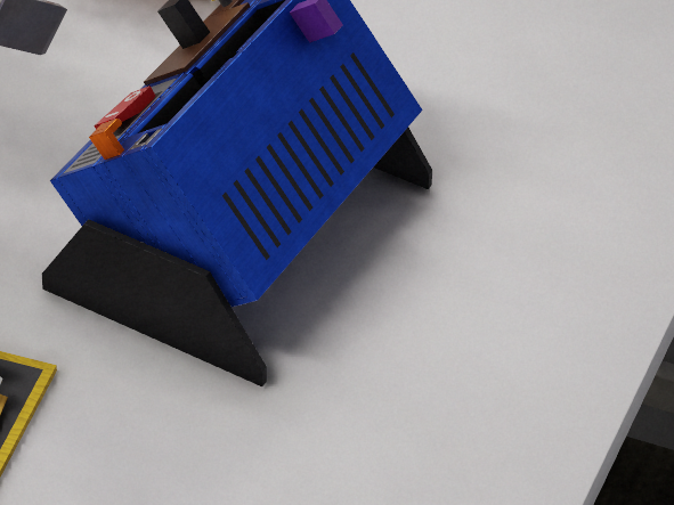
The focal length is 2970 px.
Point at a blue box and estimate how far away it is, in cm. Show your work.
Position in the image: (157, 260)
Opposite edges: (120, 324), (369, 28)
Apparent size = √((369 − 120)² + (324 − 28)²) = 387 px
Physical size ≈ 23.0 cm
Depth = focal length × physical size ÷ apparent size = 2970 × 23.0 ÷ 387 = 176.5 cm
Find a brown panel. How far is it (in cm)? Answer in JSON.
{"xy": [179, 22], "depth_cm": 175.6}
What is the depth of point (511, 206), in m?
1.81
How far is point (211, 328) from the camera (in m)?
1.69
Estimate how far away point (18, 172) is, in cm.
183.5
